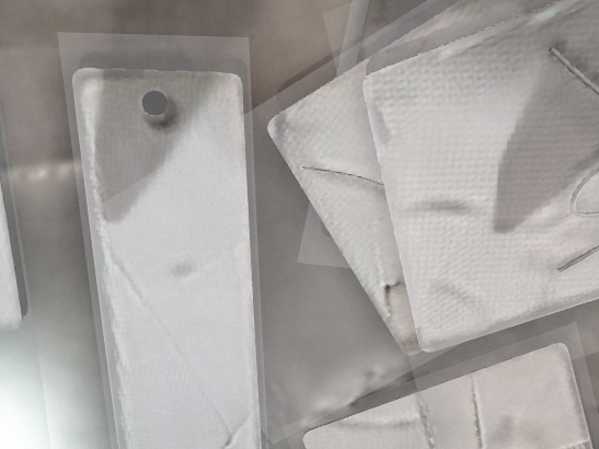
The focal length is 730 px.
Pixel (402, 438) sits 6.3 inches from the camera.
In this image, the depth of pixel (381, 265) is roughly 5.6 inches.
From the lens, pixel (484, 313) is about 5.7 inches away.
Measured point to point, pixel (147, 85) and pixel (480, 225) are 2.6 inches apart.
Depth-wise, of pixel (492, 321) and pixel (147, 85), the nearer is pixel (147, 85).
In the real scene, pixel (484, 313) and pixel (381, 265) are separated by 0.9 inches, point to point.
Straight-line distance, pixel (492, 321) to pixel (402, 438): 1.4 inches.
